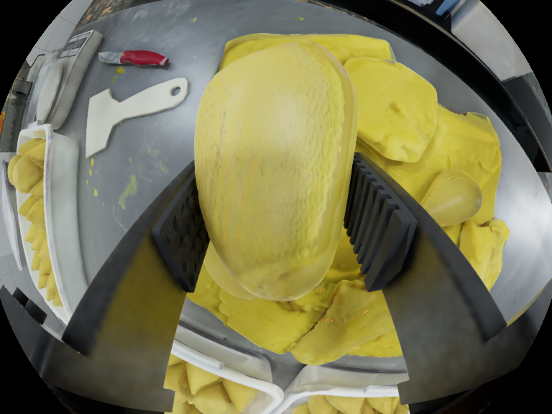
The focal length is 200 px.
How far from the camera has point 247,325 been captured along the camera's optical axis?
19.1cm

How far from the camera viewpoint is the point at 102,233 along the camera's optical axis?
0.237 metres

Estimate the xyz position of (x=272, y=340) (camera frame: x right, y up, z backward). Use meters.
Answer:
(-0.004, -0.150, -0.191)

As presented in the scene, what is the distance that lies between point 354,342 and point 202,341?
0.194 metres

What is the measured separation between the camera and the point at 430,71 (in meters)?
0.153

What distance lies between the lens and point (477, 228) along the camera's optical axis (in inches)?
5.70

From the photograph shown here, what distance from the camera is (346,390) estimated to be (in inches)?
6.26

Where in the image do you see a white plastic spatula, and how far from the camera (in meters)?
[146, 102], 0.192 meters

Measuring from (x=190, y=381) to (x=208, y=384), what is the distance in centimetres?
2.4

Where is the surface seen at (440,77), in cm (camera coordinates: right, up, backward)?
(20.5, 16.1, -15.2)

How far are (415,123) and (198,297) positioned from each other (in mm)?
277

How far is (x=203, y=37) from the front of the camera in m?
0.177

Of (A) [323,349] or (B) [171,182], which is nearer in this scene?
(B) [171,182]

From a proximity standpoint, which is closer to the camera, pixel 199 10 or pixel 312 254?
pixel 312 254

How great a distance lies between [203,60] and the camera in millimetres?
182

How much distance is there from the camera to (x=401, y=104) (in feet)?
0.438

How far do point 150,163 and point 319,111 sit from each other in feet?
0.769

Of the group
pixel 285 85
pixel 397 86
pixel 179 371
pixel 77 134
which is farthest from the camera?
pixel 77 134
